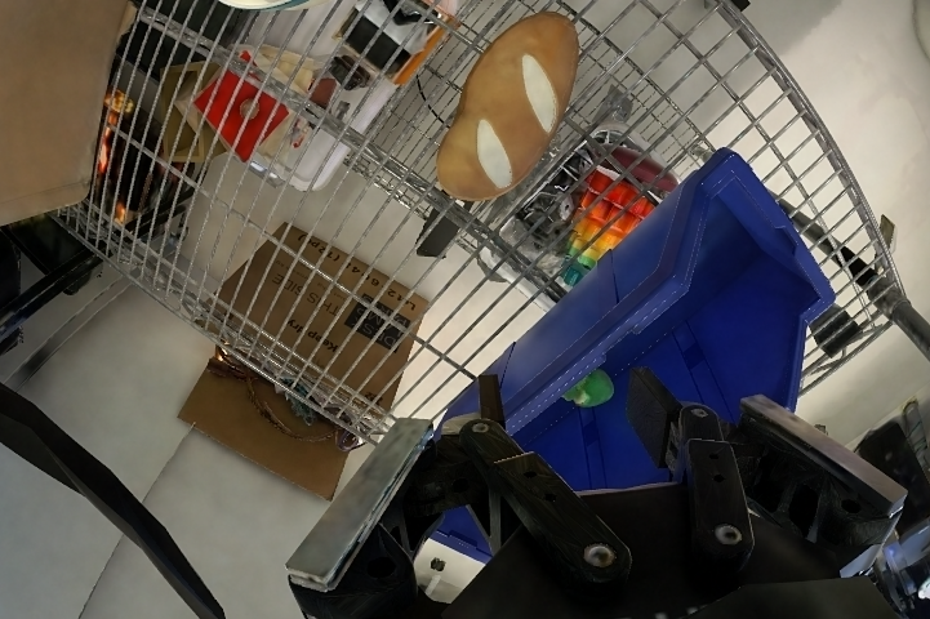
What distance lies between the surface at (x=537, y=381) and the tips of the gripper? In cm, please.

The fingertips are 8.9cm from the surface at (x=537, y=381).

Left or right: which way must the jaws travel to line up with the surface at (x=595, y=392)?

Right for the surface at (x=595, y=392).

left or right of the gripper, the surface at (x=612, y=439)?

From what I can see, right.

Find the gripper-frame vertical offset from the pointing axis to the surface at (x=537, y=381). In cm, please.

It's 3.2cm down in the gripper's frame.

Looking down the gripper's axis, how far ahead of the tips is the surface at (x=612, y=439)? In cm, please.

Estimated 16.2cm.

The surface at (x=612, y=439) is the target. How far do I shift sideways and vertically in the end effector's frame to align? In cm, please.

Go 8.4cm to the right and 12.1cm down.

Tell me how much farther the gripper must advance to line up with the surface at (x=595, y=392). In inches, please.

7.1in ahead.

